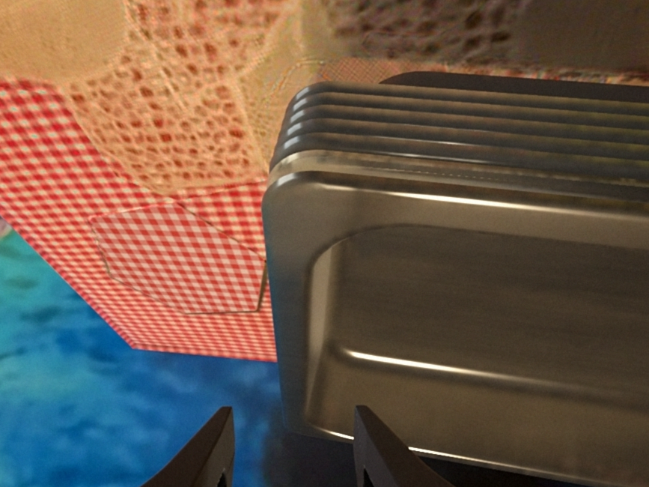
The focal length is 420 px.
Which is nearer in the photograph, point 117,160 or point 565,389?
point 117,160

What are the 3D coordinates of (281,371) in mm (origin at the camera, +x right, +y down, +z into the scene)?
(-25, 68, 220)

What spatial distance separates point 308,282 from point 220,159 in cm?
12.8

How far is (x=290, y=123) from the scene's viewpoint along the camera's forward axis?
134mm

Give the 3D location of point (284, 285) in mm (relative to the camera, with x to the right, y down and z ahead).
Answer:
(-16, 16, 153)

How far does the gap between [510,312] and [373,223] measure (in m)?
0.176

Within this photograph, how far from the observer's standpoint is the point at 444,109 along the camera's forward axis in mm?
133

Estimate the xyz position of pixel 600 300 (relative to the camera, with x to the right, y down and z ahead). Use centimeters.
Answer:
(14.8, 3.1, 24.1)

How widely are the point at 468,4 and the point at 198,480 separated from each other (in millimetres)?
185

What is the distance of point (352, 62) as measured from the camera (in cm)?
19.3

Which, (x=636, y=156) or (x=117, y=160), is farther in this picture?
(x=117, y=160)

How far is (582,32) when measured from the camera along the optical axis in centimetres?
17.6

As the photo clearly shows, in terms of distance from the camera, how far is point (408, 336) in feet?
0.990

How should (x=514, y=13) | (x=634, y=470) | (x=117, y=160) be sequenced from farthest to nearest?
(x=634, y=470) > (x=117, y=160) > (x=514, y=13)

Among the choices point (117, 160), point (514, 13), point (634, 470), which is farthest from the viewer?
point (634, 470)

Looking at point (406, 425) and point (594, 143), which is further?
point (406, 425)

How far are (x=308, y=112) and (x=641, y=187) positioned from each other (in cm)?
9.2

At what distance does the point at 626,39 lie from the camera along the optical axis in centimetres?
17.6

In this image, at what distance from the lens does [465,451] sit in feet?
0.995

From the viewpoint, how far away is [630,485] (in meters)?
0.299

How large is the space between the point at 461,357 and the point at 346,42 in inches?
9.22

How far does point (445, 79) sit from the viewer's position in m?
0.181

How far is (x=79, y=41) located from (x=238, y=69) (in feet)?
0.263
